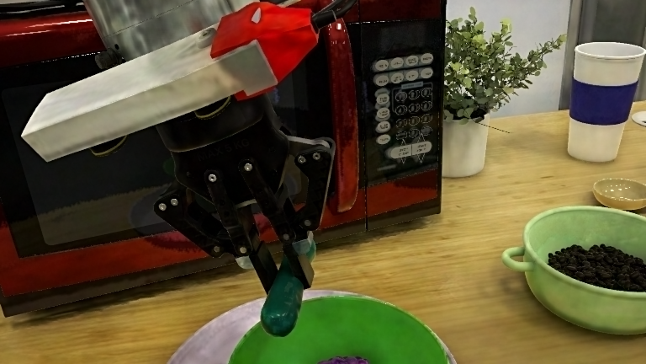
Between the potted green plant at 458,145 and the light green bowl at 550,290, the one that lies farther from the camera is the potted green plant.
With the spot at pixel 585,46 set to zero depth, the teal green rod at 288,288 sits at -17.2 inches.
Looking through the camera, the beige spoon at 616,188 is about 28.9 inches away.
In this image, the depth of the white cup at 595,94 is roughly 30.7 inches.
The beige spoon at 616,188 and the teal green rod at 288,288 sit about 21.3 inches from each other.
